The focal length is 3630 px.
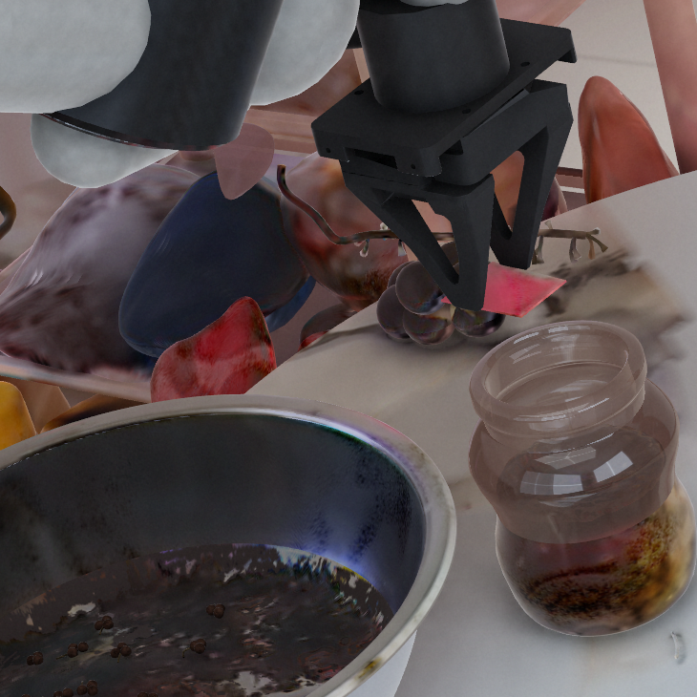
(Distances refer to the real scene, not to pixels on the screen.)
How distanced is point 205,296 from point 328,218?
0.303 feet

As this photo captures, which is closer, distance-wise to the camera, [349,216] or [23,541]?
[23,541]

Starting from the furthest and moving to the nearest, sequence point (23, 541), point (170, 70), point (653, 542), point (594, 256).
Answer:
point (594, 256), point (23, 541), point (653, 542), point (170, 70)

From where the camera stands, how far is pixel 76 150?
110.0cm

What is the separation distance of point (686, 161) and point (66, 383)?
0.373 metres

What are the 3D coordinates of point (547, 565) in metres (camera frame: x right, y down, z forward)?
(0.080, 0.087, 1.451)

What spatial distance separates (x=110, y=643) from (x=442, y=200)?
0.778 ft

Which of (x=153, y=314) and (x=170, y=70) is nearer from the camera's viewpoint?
(x=170, y=70)

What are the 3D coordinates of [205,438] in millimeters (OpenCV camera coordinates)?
(-61, 39, 1557)

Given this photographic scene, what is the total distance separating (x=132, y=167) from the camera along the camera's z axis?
1.115 meters

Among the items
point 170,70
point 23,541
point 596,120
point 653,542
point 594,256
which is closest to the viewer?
point 170,70

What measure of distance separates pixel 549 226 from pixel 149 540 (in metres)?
0.264

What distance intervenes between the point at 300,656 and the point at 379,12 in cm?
26.6

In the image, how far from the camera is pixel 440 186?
147.1 centimetres

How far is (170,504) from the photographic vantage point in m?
1.567

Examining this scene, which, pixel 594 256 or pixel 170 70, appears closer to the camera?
pixel 170 70

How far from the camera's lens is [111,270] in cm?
210.6

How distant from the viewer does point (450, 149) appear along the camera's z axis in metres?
1.461

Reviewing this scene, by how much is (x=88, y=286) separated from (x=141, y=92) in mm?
1034

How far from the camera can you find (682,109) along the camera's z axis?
2.022 metres

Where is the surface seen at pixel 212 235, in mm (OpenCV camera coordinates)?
(-75, -62, 2002)

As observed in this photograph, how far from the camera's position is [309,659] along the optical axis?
149.0cm

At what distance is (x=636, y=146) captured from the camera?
6.352ft
